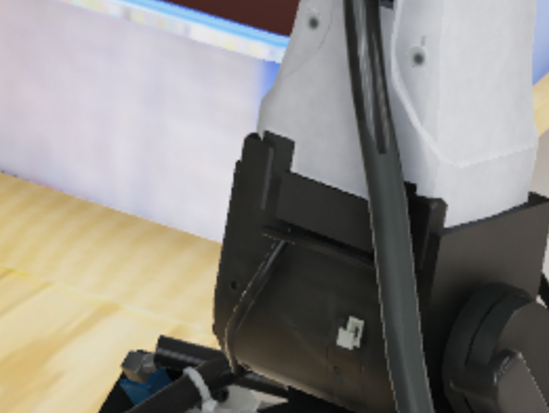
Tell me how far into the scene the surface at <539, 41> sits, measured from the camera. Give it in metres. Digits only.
1.73
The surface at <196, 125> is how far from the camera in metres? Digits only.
1.60
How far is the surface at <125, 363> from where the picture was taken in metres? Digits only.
1.24
